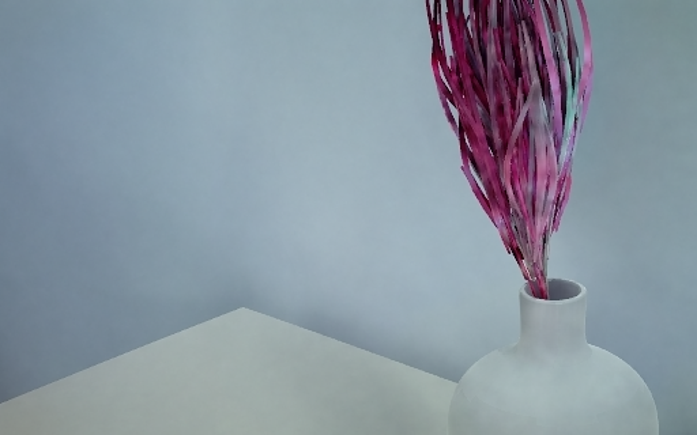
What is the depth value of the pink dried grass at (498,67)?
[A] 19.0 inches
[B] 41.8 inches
A
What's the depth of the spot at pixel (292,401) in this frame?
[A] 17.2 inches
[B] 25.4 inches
B
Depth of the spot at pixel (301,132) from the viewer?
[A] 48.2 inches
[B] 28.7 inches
B
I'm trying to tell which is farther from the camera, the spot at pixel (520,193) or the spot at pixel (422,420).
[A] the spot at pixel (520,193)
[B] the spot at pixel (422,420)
B
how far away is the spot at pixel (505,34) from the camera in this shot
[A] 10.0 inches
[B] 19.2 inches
B
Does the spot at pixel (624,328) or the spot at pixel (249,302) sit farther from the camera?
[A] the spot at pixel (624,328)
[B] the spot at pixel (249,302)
B
